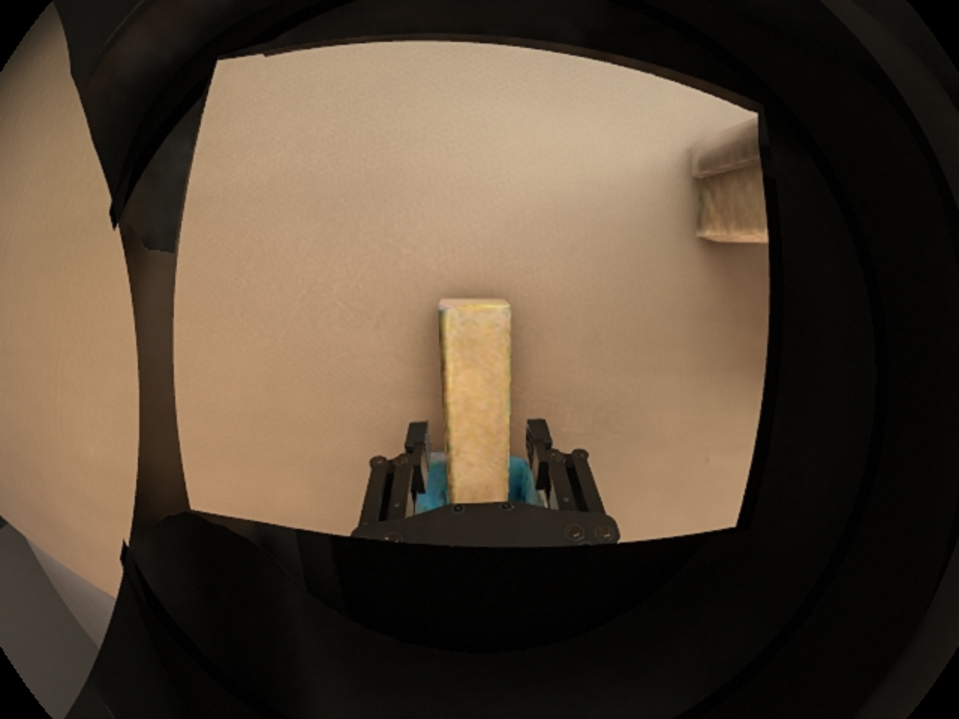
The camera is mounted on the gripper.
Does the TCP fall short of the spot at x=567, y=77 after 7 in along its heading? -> No
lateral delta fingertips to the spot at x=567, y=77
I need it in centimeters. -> Roughly 5.3 cm to the right.
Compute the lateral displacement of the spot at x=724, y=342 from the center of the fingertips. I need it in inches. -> I'd say 6.3 in to the right.
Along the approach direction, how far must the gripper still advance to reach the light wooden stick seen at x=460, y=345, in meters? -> The light wooden stick seen at x=460, y=345 is 0.017 m ahead.
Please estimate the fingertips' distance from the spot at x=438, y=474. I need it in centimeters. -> My estimate: 6.3 cm.
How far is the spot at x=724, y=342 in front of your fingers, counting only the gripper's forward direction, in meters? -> It's 0.045 m.
